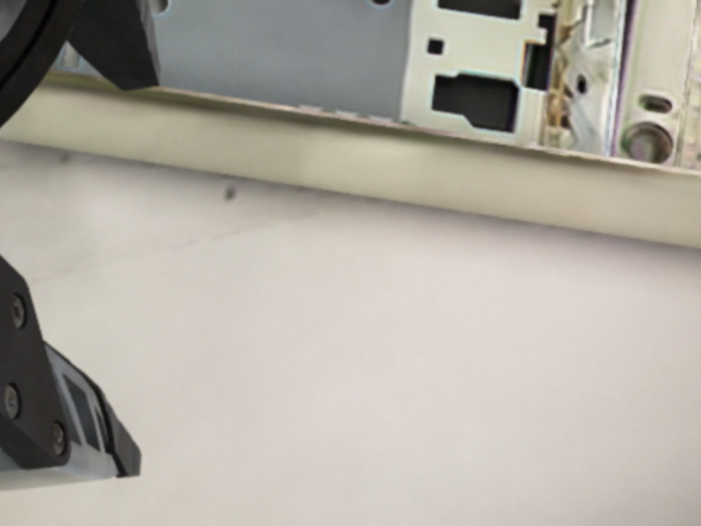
How far does the point at (652,170) lie from the point of view of this shot?
Options: 57.7 cm | 86.5 cm
Answer: 57.7 cm
Between the point at (462,417) and the off-white plastic container located at (192,142), how far is it?
Options: 8.2 cm | 15.5 cm
Answer: 8.2 cm
Depth estimate for the off-white plastic container located at (192,142), please.
Options: 59.6 cm | 154.4 cm | 96.0 cm
Answer: 59.6 cm
What is the depth value of the point at (278,219)?
Options: 60.8 cm | 125.6 cm
Answer: 60.8 cm
I need the actual distance from the point at (278,219) to the point at (48,101), not the on-screen one.
Options: 5.7 cm | 16.1 cm | 9.6 cm
Answer: 5.7 cm
Estimate depth: the point at (227,412).
Options: 35.0 cm | 58.7 cm
Answer: 58.7 cm
Find the distance between the point at (535,402) and the camera.
Options: 98.0 cm | 59.3 cm
Answer: 59.3 cm
dist the point at (535,402) to the point at (227,412)?
Options: 6.5 cm | 4.0 cm
Answer: 6.5 cm
